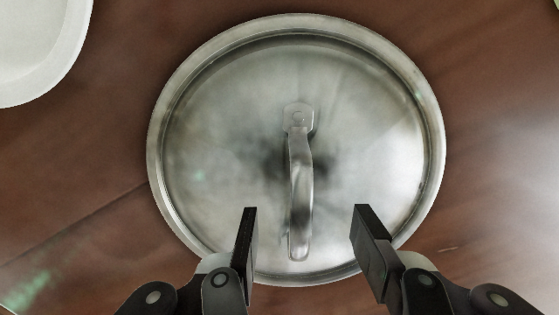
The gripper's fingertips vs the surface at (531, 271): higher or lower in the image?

In the image, the gripper's fingertips appear higher than the surface at (531, 271).

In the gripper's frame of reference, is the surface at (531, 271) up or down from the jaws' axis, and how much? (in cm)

You'd move 8.2 cm down.

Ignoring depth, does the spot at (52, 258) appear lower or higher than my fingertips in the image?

In the image, the spot at (52, 258) appears lower than the fingertips.

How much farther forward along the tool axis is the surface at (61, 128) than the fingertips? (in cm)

Roughly 3.8 cm ahead of the tips.

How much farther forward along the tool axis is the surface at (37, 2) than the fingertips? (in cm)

Roughly 3.3 cm ahead of the tips.

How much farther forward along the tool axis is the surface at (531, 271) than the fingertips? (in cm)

Roughly 3.7 cm ahead of the tips.

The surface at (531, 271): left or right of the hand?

I'm going with right.

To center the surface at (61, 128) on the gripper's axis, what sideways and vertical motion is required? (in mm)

You'd move 152 mm left and 42 mm up.

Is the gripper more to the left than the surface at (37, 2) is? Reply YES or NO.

NO

